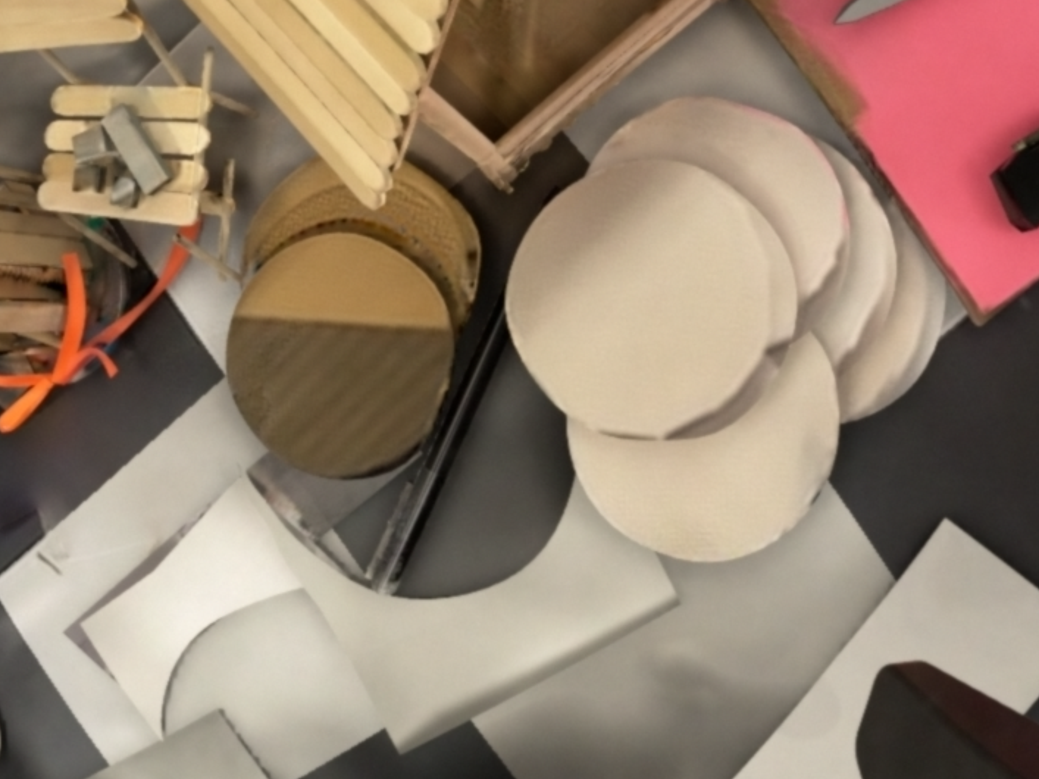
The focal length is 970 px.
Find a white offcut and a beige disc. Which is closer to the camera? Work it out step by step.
White offcut: at (587, 603), depth ≈ 29.5 cm
Beige disc: at (684, 344), depth ≈ 25.4 cm
Depths: 25.4 < 29.5
Closer: beige disc
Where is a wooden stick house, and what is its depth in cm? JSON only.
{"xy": [410, 15], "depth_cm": 16.5}
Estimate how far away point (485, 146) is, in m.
0.25
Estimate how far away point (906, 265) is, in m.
0.26
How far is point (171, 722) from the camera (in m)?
0.35
